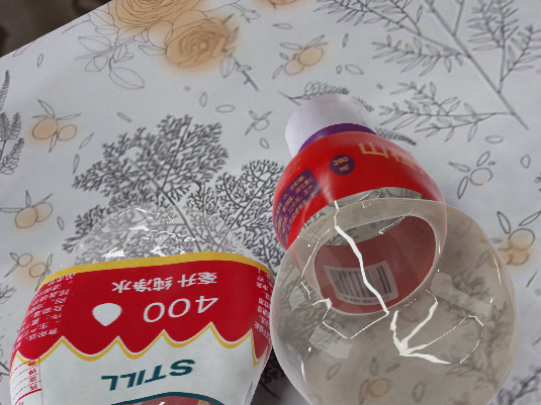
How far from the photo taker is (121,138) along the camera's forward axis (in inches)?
38.13

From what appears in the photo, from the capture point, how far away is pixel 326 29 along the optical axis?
0.97 meters

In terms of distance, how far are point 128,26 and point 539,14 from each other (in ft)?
0.57

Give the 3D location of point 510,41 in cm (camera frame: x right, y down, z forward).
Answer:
(8.6, -5.8, 93.0)

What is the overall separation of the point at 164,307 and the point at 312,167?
6.6cm

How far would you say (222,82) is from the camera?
3.187ft

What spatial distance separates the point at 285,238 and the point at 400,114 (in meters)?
0.11

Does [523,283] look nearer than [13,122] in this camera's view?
Yes

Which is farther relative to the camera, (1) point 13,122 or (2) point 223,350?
(1) point 13,122

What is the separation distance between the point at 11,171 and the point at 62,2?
158mm

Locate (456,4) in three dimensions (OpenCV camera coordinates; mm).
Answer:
(69, -73, 956)

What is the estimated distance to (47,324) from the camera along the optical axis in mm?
839

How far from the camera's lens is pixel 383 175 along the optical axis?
825mm

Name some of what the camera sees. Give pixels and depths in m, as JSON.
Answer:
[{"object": "plastic bottle", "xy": [373, 349], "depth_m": 0.769}]

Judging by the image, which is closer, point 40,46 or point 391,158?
point 391,158

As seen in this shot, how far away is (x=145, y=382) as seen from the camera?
807 millimetres

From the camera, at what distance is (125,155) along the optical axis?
96.1 centimetres

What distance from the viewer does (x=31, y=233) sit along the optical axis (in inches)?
37.30
